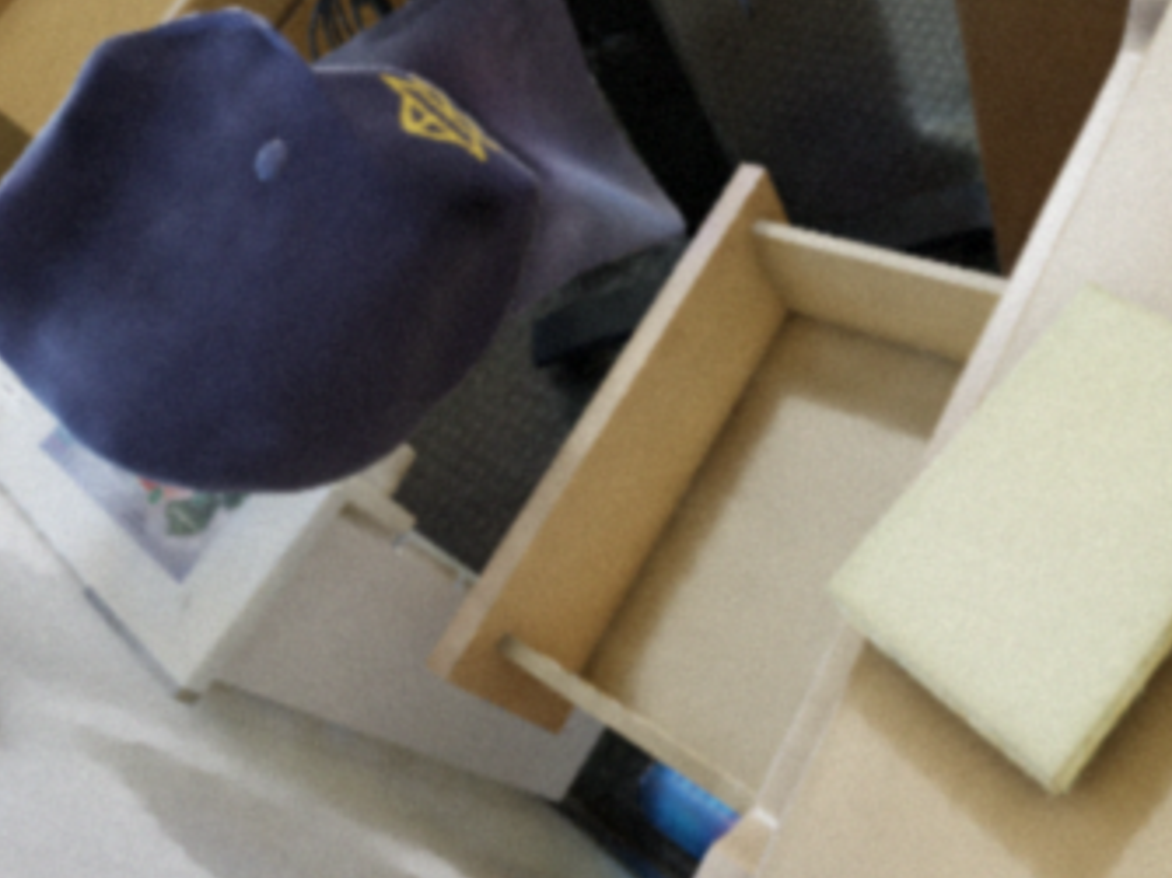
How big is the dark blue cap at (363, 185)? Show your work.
True size ~ 24.3 cm
Edge pixels: (14, 375), (587, 64)
Apparent size = sqrt((587 - 14)**2 + (375 - 64)**2) = 652 px
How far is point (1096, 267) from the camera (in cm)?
30.0
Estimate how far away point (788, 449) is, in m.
0.688
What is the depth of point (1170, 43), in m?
0.336
